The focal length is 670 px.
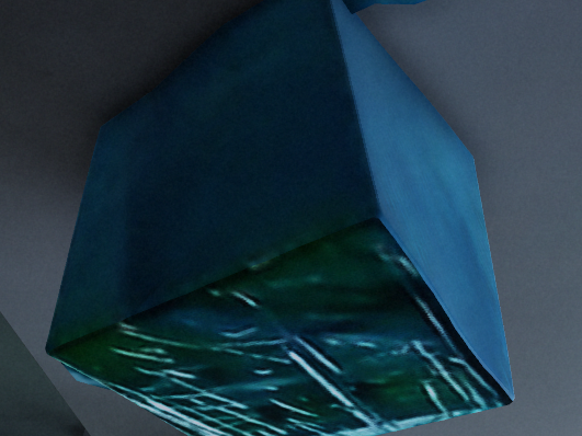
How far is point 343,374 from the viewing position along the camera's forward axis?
16.4cm

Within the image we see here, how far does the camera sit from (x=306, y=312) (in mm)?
143

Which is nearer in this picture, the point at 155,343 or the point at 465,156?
the point at 155,343

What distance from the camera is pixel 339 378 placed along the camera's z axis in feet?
0.54

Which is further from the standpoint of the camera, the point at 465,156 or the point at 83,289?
the point at 465,156

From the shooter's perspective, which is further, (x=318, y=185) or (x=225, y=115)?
(x=225, y=115)

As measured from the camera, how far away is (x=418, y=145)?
0.18 m

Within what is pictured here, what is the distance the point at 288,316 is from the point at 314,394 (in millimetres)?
38

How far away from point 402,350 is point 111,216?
82mm

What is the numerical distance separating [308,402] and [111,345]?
0.177 ft

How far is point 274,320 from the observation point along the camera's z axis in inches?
5.73

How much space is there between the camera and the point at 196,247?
0.476ft

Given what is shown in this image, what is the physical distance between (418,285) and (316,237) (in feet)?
0.08

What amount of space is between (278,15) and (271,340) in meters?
0.08

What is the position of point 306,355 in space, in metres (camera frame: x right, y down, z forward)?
(0.004, 0.032, 0.157)

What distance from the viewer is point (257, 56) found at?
17.2 centimetres

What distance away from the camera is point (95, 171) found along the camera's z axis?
19.8cm

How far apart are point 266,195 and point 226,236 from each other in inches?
0.47

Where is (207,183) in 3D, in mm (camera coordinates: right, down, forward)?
(-19, -8, 156)

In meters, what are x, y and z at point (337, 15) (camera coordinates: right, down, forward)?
(0.011, -0.049, 0.164)

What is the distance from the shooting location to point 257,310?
143 millimetres

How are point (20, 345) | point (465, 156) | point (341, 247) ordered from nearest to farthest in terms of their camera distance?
point (341, 247) < point (465, 156) < point (20, 345)

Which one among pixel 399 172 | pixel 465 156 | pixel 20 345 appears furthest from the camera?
pixel 20 345
